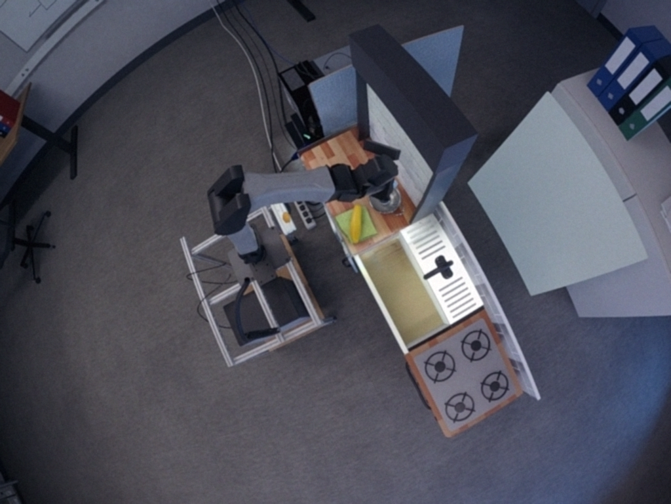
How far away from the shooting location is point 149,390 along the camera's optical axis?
1452 millimetres

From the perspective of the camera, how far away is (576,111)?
0.711m

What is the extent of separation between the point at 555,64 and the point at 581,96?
1350mm

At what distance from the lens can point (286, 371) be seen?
1380 millimetres

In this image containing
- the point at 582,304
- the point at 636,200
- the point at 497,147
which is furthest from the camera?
the point at 497,147

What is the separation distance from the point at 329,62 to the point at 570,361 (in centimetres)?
181.2

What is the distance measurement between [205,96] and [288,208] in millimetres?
1415

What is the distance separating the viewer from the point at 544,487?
3.453ft

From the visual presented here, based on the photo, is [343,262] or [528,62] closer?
[343,262]

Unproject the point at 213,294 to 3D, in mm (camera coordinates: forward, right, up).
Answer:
(1499, -635, -224)

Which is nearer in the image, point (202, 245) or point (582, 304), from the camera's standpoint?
point (202, 245)

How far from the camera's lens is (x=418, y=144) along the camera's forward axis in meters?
0.552

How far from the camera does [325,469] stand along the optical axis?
1259 mm

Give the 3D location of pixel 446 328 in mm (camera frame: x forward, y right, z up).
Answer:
(842, 328, -226)

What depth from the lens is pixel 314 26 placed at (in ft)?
5.827

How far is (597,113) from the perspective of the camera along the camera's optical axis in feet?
2.241

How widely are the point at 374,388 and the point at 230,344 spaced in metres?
0.741
